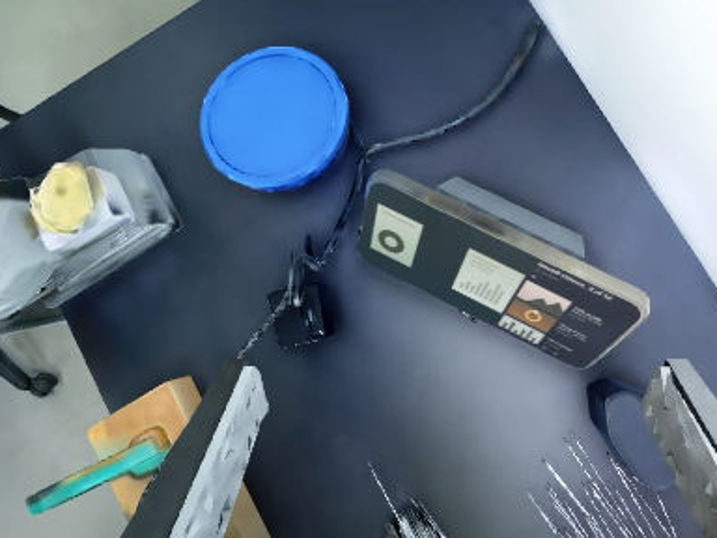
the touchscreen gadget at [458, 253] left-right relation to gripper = right
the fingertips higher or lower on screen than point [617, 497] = higher
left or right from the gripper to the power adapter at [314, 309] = left
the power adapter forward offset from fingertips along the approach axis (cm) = 15
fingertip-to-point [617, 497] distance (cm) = 25
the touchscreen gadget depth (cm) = 25
